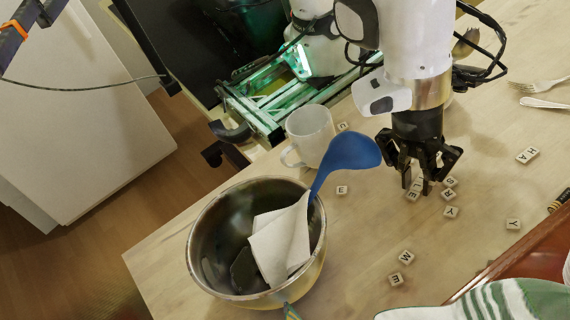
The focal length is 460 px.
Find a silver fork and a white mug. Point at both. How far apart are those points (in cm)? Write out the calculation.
Silver fork: at (546, 85), depth ≈ 83.6 cm
White mug: at (310, 142), depth ≈ 79.5 cm
Difference in the image plane ≈ 44.4 cm
Depth difference = 83.6 − 79.5 = 4.1 cm
Straight-line distance = √(difference in the image plane² + depth difference²) = √(44.4² + 4.1²) = 44.6 cm
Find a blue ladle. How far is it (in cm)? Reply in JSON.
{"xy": [350, 143], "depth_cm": 64.4}
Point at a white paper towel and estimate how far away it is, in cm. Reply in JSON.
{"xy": [270, 242], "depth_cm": 67.6}
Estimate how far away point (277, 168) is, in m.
0.900
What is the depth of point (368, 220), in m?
0.771
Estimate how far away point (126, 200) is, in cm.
237.0
